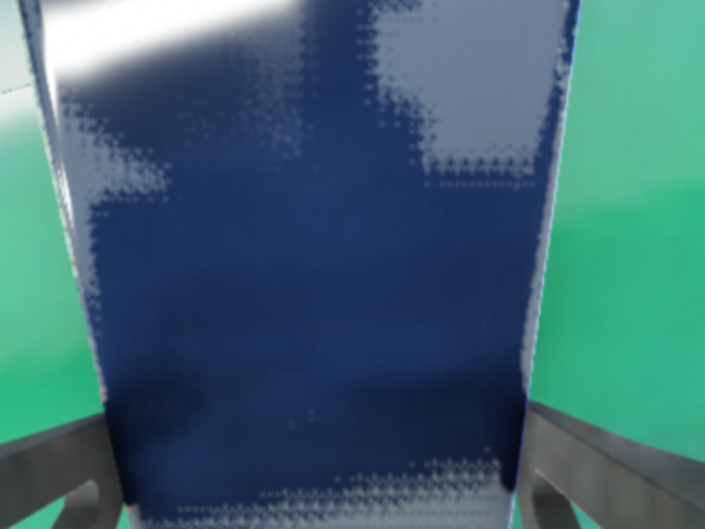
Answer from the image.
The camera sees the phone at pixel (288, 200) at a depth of 89 mm.
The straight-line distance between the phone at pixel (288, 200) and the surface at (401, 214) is 16 mm.
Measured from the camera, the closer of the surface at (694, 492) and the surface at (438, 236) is the surface at (694, 492).
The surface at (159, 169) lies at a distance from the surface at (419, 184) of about 37 mm.
